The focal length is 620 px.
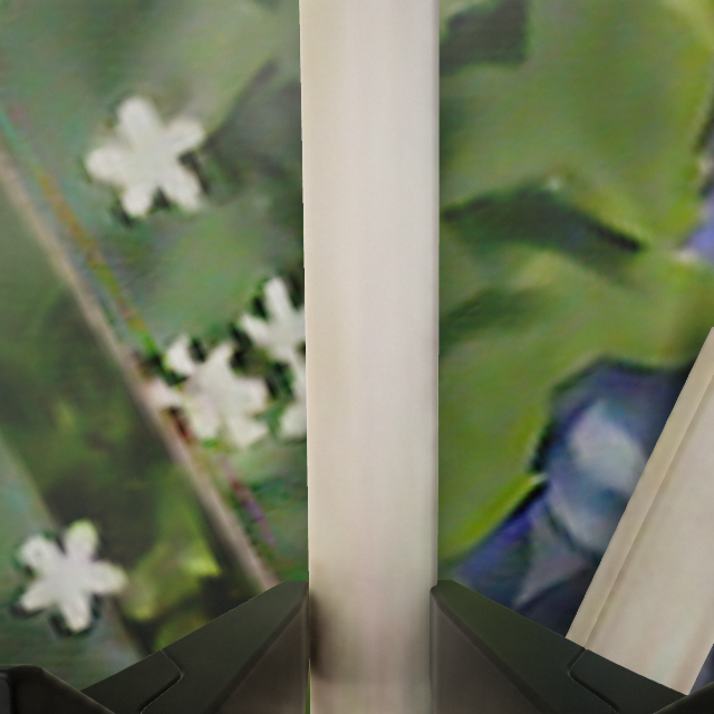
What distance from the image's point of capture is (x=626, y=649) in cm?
12.0

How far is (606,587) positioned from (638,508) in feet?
0.052

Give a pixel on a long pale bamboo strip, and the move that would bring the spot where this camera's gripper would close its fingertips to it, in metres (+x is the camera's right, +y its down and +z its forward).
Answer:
[366,403], offset (0.001, -0.034, -0.011)

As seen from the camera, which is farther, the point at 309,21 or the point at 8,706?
the point at 309,21

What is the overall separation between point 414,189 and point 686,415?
0.224ft

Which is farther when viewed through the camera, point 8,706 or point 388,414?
point 388,414

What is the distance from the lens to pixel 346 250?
86 millimetres

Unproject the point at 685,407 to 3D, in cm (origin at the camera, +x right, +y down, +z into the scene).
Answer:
(6.1, 0.9, 11.5)

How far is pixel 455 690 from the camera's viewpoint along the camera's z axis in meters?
0.074

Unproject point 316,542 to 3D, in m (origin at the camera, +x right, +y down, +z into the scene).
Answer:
(-0.006, 0.027, 0.090)

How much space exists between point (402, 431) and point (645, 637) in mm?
73

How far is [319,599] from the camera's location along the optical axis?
0.091 metres

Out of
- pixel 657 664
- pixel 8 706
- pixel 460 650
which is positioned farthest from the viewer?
pixel 657 664

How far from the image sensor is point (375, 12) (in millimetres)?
83

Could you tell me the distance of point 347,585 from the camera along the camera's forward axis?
9.0 cm

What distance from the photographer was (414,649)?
91mm

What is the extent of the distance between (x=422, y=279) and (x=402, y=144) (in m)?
0.018

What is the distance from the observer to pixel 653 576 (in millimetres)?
118
